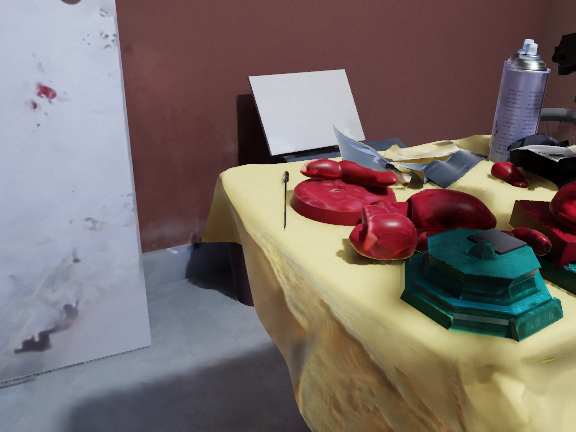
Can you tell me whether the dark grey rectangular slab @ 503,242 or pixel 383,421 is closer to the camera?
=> Pixel 383,421
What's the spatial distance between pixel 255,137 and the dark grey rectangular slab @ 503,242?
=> About 1412 millimeters
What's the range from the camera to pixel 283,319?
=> About 537 millimeters
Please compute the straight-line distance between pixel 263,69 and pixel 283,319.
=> About 1355 millimeters
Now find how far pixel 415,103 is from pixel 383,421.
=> About 1891 millimeters
